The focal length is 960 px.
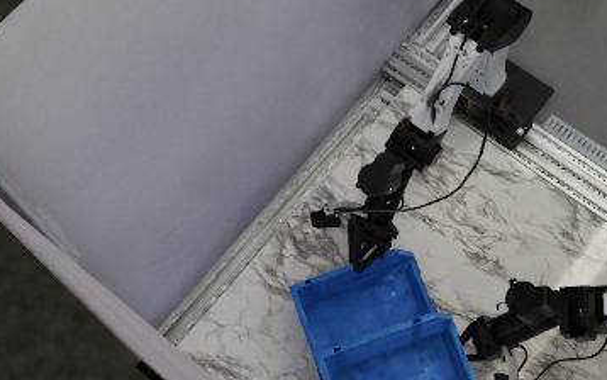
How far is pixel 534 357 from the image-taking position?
1.717 metres

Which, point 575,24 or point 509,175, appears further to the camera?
point 575,24

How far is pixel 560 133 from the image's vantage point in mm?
1885

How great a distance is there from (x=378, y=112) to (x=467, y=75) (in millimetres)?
429

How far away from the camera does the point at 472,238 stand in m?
1.811

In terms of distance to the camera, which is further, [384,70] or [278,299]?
[384,70]

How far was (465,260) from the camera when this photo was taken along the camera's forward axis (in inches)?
70.67

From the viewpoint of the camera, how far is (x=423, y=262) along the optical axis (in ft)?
5.903

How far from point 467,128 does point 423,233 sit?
0.240 meters

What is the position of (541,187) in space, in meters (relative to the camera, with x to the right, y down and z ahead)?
(0.461, -0.005, 1.841)

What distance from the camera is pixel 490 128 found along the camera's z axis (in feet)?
6.163

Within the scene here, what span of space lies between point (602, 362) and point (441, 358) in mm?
321

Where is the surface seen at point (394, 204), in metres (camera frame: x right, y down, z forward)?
(0.156, 0.025, 1.645)

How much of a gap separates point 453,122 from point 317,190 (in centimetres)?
30.5

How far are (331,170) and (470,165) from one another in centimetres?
27.2

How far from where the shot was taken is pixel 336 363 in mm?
1572

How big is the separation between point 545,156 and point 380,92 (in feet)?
1.188

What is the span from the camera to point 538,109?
74.52 inches

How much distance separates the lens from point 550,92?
6.251ft

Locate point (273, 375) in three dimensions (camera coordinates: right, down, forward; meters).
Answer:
(-0.053, 0.335, 1.737)
